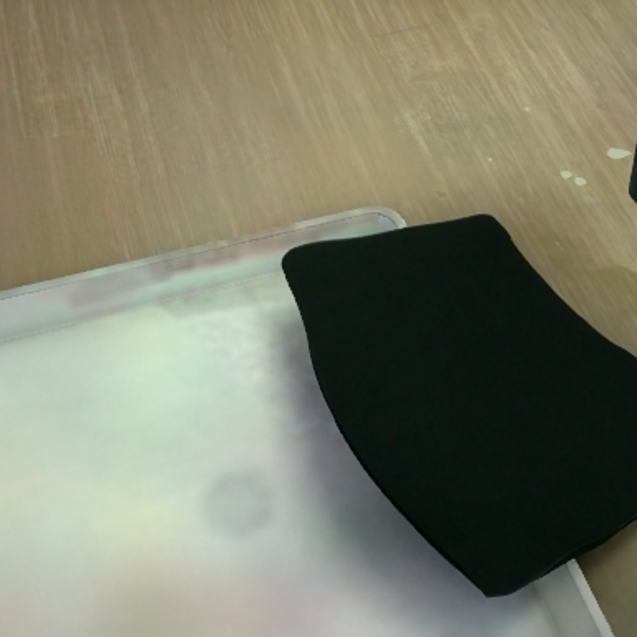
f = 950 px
1. What is the distance between the camera and the black folded cloth @ (x=447, y=380)? Use inches.
19.1 inches
2. How wide is the black folded cloth @ (x=447, y=380) from the gripper's point of view? Use inches.
8.6 inches
